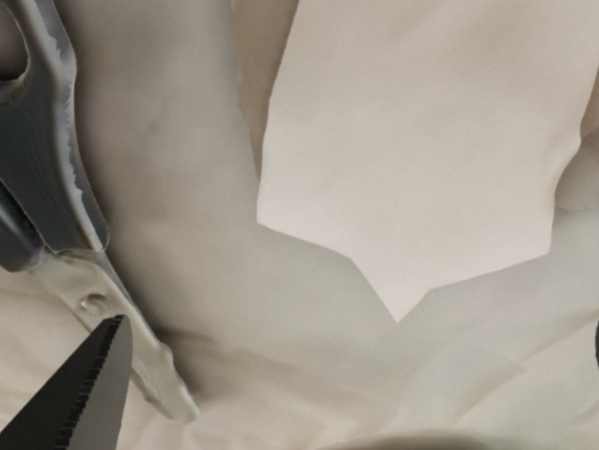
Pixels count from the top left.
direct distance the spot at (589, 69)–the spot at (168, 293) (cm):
10
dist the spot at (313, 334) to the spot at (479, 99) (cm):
9
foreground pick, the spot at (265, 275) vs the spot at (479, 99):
spot at (479, 99)
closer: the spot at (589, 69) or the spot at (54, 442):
spot at (54, 442)
